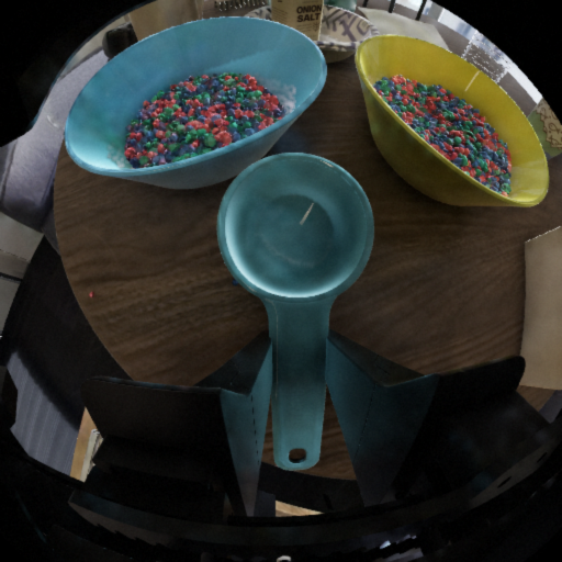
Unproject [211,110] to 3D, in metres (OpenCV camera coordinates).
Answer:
(-0.053, -0.129, 0.163)

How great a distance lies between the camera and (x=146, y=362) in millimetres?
147

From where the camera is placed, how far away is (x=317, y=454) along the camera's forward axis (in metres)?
0.103

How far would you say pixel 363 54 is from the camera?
0.129m

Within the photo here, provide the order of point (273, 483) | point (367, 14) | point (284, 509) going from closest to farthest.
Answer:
point (367, 14) → point (284, 509) → point (273, 483)

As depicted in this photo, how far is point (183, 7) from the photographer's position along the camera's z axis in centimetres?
14.9

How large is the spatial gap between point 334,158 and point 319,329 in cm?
14.0

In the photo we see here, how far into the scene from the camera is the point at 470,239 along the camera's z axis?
169mm

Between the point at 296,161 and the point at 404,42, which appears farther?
the point at 404,42

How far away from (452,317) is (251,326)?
140 mm

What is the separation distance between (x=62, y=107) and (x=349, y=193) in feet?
4.452

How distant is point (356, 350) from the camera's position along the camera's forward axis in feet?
0.266

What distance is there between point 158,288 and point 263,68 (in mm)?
190

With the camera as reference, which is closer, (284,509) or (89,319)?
(89,319)

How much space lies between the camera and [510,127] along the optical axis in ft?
0.463

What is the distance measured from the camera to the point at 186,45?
148 mm

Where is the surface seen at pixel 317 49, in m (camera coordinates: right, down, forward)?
(0.024, -0.149, 0.120)

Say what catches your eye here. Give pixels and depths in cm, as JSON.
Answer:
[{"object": "blue bowl", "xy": [97, 102], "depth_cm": 12.9}, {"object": "blue measuring cup", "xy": [279, 204], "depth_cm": 12.7}, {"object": "yellow bowl", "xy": [444, 181], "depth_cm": 12.5}]
